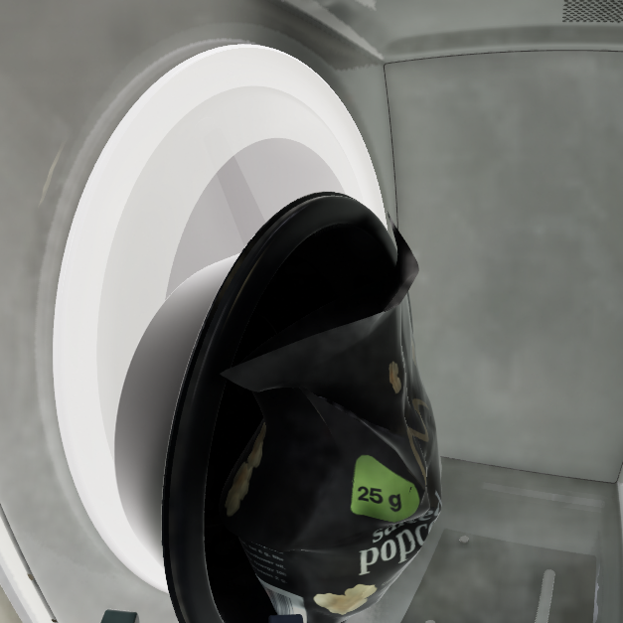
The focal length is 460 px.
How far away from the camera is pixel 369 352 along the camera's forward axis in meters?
0.12

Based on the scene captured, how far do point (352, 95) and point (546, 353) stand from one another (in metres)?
0.24

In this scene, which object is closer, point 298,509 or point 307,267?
point 298,509

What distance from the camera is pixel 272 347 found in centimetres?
14.1

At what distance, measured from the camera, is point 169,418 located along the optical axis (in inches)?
4.24

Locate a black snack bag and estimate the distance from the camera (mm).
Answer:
(318, 553), 124 mm

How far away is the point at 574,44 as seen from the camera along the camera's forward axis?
0.25 metres

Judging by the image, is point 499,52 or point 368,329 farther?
point 499,52

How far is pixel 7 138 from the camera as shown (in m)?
0.09

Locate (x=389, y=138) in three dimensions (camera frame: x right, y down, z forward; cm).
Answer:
(6.6, -13.8, 35.1)

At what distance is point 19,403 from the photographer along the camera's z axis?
10.2 centimetres

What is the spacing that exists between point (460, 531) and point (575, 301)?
19.4 cm

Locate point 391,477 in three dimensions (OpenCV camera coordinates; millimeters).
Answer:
(23, 45, 119)

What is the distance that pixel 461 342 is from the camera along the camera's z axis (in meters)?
0.37

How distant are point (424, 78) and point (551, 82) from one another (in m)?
0.10

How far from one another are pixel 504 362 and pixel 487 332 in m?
0.03

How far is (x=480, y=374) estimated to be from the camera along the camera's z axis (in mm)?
371

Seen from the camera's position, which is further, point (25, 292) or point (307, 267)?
point (307, 267)
